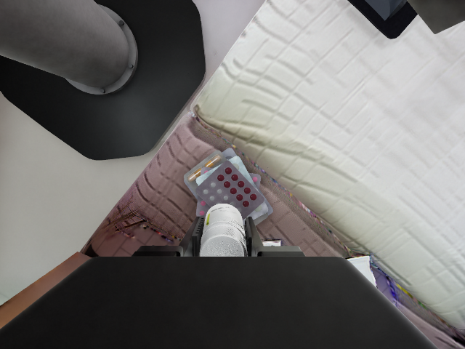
The pill blister pack at (x=213, y=188) is positioned to the gripper's left.
For the TCP to aim directly at the blister pack at (x=244, y=172), the required in-plane correction is 2 cm to the right and 4 cm up.
The axial distance from the jaws to the pill blister pack at (x=213, y=188) is 5 cm.
The blister pack at (x=244, y=172) lies ahead of the gripper tips, along the gripper axis, by 5 cm.
